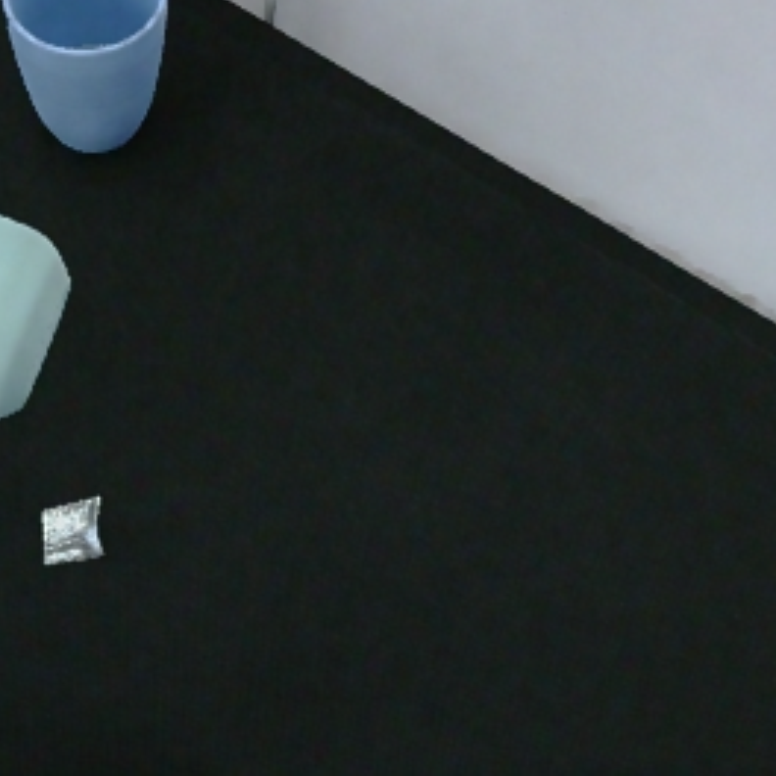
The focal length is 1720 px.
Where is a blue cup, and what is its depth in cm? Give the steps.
Location: (83, 77)
Edges: (11, 41), (163, 41)
Size in pixels = 163 - 11 = 152 px
Actual size ≈ 7.3 cm
Distance from the camera = focal length × actual size / size in pixels = 1720 × 7.3 / 152 = 82.6 cm
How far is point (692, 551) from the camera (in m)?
0.789
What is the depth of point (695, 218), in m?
0.843
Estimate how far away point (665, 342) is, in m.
0.844
